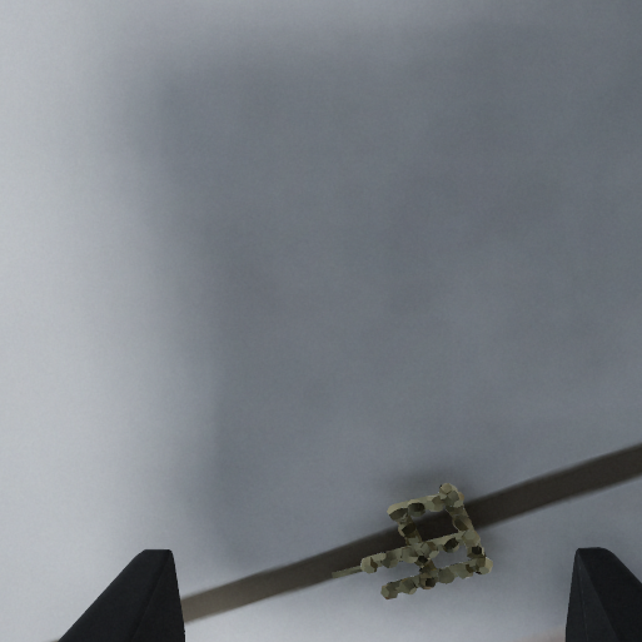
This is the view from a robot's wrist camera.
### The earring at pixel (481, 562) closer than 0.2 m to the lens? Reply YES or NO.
YES

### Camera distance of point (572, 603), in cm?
10.8 cm

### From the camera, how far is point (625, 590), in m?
0.096 m

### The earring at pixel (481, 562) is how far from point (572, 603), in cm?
2.0 cm

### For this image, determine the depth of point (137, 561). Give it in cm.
10.4 cm

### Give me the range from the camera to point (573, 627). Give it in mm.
108 mm

